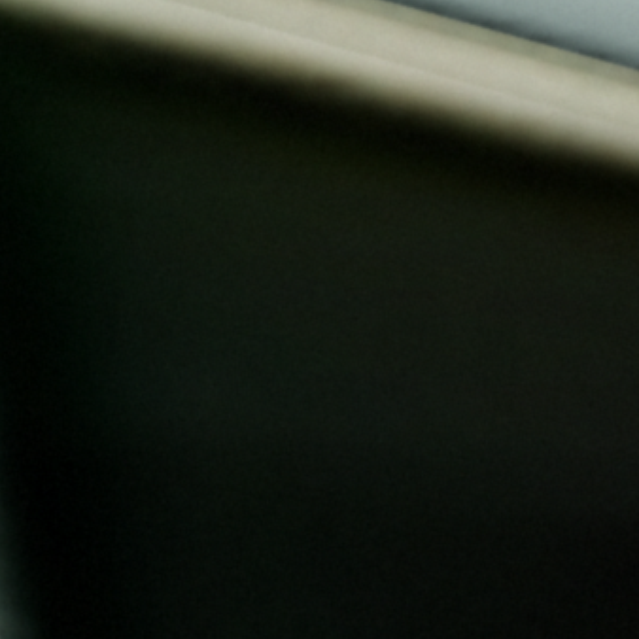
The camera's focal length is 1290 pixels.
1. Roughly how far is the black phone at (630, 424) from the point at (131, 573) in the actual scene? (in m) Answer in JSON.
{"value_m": 0.041}
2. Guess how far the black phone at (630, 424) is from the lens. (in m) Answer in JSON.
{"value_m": 0.089}
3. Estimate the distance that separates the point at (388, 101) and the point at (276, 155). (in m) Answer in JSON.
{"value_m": 0.009}
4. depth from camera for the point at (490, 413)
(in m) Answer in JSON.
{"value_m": 0.091}
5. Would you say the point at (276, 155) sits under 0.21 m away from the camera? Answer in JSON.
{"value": true}
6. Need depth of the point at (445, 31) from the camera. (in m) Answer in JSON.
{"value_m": 0.085}
